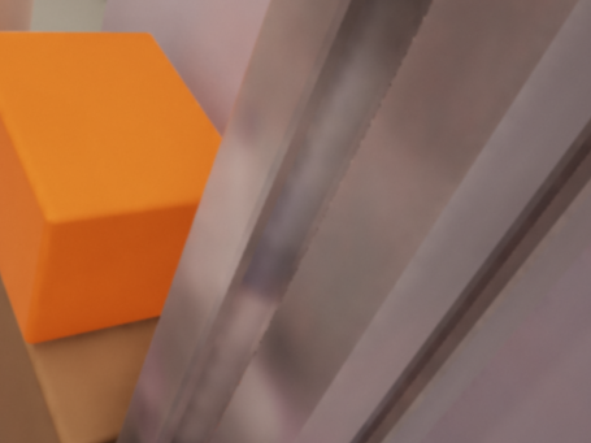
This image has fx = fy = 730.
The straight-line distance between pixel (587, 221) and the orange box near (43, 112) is 0.10 m.
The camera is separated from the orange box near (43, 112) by 0.13 m.
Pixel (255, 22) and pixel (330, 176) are 0.07 m apart.
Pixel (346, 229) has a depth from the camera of 0.07 m.
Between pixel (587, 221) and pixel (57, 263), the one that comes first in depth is pixel (587, 221).
